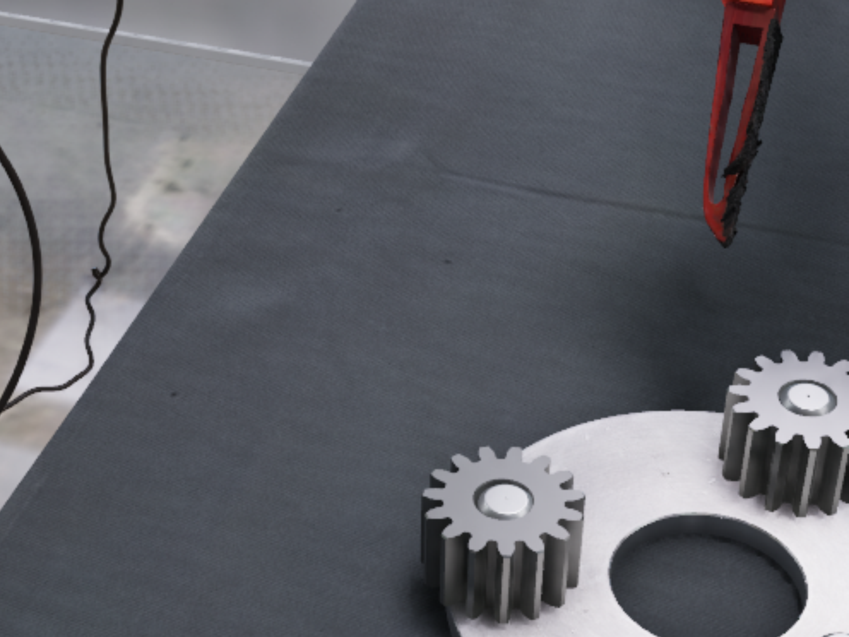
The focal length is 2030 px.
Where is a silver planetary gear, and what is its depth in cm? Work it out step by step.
Position in the image: (466, 565)
Endpoints: (503, 458), (503, 622)
Span in the image = 622 - 458 = 164 px
True span: about 4.4 cm
Depth = focal length * true span / span in the image = 2030 * 4.4 / 164 = 54.5 cm
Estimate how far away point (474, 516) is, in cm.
52.6
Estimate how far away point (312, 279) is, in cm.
66.3
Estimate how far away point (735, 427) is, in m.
0.554
